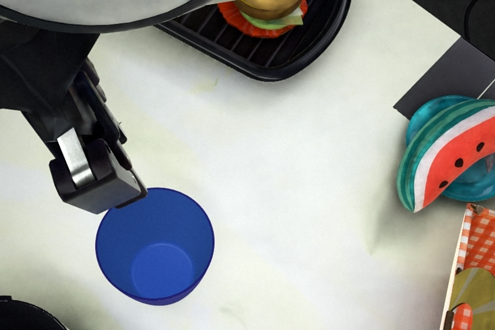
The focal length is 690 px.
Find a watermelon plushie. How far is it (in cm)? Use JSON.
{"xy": [454, 126], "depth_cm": 53.6}
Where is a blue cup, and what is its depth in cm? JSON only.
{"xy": [161, 228], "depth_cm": 51.7}
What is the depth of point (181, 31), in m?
0.578
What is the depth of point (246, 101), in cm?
59.1
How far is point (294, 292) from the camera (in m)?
0.531
